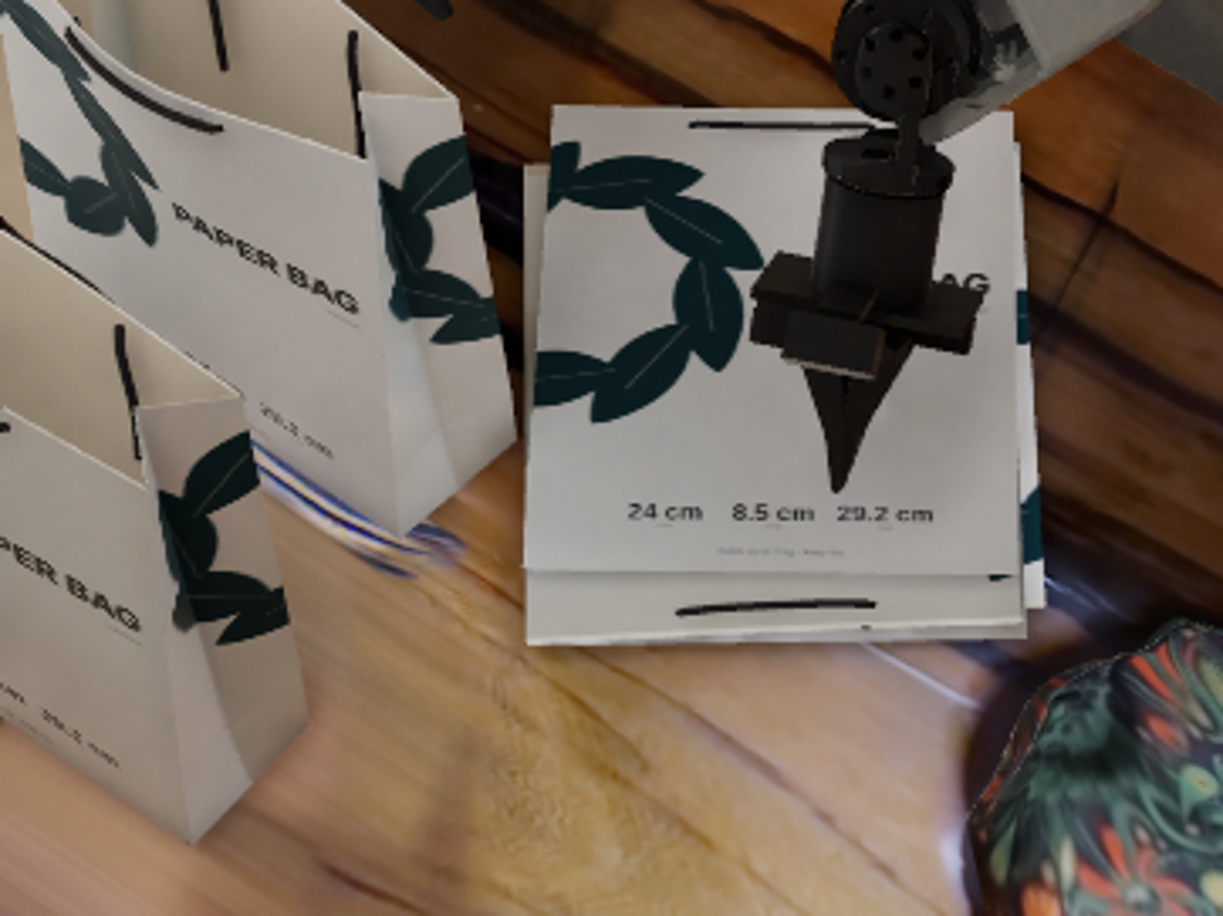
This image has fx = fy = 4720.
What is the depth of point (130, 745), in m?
2.200
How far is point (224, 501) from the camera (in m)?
2.102
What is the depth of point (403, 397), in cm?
227.8
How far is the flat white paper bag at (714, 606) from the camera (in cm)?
232.2
